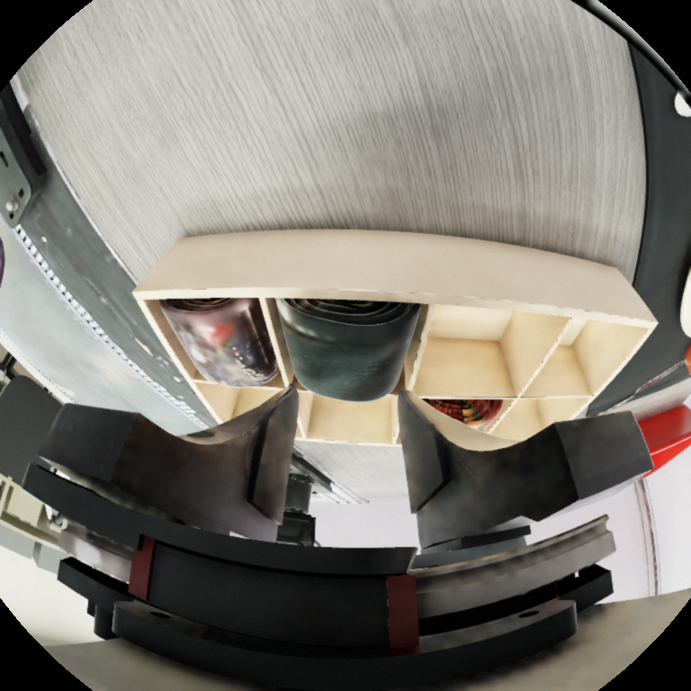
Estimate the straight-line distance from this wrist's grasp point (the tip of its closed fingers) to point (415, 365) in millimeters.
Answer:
40

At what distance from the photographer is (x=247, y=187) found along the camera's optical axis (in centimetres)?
14.0

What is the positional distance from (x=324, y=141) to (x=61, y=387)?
0.650m

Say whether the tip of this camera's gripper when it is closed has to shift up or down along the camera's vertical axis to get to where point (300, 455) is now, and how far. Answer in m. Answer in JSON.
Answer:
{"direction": "down", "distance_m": 0.150}

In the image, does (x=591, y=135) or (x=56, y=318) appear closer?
(x=591, y=135)

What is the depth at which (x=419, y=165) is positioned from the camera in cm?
12.5

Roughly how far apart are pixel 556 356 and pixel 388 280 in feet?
0.552

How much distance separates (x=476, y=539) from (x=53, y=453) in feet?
0.310

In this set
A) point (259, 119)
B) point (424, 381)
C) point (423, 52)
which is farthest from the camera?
point (424, 381)

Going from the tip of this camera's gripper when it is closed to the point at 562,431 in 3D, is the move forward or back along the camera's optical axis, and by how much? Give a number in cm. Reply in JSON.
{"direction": "back", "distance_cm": 10.7}

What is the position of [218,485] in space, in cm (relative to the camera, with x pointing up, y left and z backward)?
(-3.3, 3.0, -6.0)

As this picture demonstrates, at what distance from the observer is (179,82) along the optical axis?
0.090m

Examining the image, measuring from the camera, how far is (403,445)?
129 millimetres

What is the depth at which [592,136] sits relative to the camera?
8.9 cm

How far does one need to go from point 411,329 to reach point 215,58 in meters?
0.166

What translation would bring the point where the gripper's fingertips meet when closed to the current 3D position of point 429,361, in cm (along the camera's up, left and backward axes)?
(0.8, -5.6, -5.5)

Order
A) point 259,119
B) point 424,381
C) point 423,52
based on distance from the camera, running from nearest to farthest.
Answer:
1. point 423,52
2. point 259,119
3. point 424,381

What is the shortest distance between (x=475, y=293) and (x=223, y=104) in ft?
0.501

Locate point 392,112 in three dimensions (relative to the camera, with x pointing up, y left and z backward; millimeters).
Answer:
(108, -22, -106)

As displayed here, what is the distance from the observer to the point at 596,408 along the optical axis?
10.99 inches

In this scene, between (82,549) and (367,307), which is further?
(367,307)

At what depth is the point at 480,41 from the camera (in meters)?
0.071

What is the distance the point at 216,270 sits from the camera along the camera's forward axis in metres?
0.134

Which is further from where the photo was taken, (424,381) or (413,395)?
(424,381)

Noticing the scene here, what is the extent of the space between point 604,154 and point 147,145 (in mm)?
259

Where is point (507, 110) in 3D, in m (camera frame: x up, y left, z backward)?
(0.113, -0.078, -0.094)

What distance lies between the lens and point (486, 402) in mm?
187
